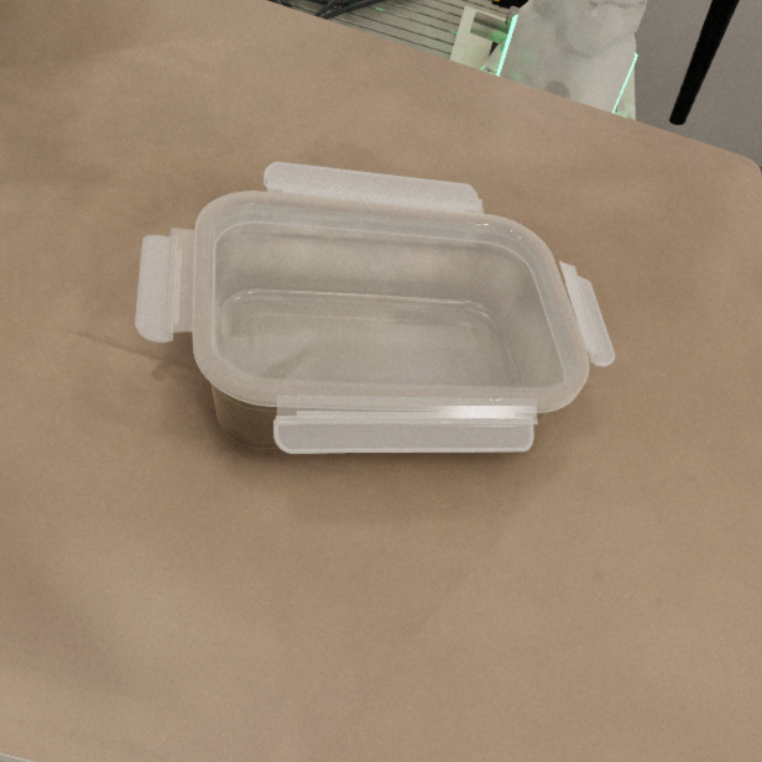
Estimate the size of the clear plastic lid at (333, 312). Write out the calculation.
True size: about 23.2 cm
Endpoints: (137, 291), (612, 343)
Apparent size = sqrt((612 - 137)^2 + (343 - 291)^2) = 478 px
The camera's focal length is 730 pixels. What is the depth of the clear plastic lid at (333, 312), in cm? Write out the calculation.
Depth = focal length * true size / apparent size = 730 * 23.2 / 478 = 35.4 cm
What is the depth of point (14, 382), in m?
0.355
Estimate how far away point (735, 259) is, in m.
0.549
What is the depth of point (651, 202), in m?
0.568
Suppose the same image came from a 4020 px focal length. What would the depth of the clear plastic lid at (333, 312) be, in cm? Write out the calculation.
Depth = focal length * true size / apparent size = 4020 * 23.2 / 478 = 195.1 cm
